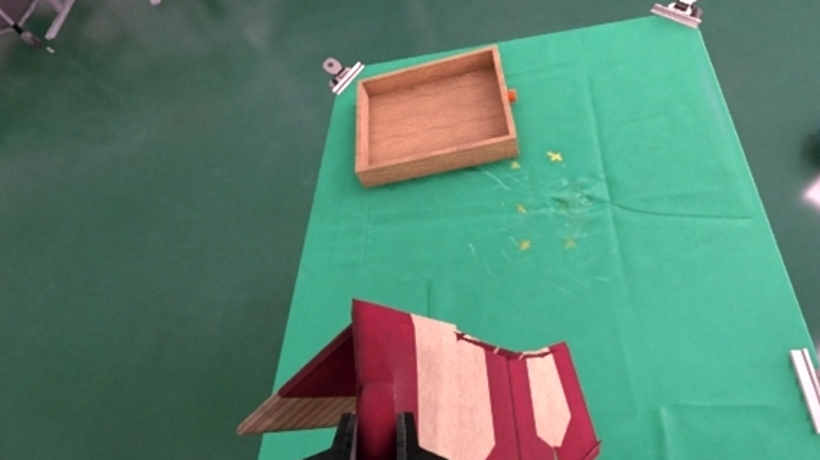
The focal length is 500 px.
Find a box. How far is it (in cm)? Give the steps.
Position in the image: (425, 103)
Opposite edges: (356, 131), (516, 98)
Apparent size = sqrt((516 - 356)**2 + (131 - 98)**2) = 163 px
Actual size ~ 24.8 cm
Distance = focal length * actual size / apparent size = 500 * 24.8 / 163 = 76.1 cm
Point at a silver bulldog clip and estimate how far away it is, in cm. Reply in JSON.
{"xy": [335, 82], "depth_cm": 94.5}
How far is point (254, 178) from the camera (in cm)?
189.0
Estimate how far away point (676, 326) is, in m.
0.539
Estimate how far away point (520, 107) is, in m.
0.768
